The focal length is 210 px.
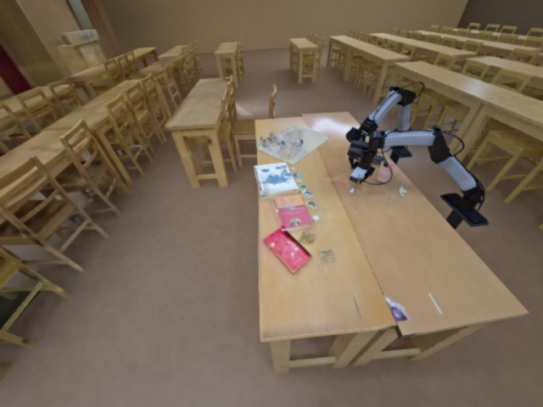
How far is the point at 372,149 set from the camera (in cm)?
96.1

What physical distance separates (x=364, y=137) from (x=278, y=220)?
0.72 metres

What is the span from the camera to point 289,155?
4.823ft

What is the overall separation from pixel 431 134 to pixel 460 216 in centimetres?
48.4

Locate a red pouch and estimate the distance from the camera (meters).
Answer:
(293, 259), 0.875 meters

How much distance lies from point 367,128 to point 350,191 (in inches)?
14.60

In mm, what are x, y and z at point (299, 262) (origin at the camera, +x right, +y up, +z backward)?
(115, -238, -866)

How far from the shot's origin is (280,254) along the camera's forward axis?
896 mm

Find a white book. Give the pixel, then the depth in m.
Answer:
(273, 181), 1.226 m

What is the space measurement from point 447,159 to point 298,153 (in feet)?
2.73

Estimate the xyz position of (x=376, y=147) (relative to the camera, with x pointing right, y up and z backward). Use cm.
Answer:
(46.5, 24.7, -95.0)

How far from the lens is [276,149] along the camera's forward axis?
151.5cm

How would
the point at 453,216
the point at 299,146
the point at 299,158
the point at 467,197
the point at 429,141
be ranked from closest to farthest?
the point at 429,141, the point at 467,197, the point at 453,216, the point at 299,158, the point at 299,146

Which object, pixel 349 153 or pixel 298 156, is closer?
pixel 349 153

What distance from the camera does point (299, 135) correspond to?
1.71 m

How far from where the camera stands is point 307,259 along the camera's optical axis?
2.873 feet

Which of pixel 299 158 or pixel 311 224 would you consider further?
pixel 299 158

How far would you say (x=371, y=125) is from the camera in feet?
3.91

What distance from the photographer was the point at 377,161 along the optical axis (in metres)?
1.36
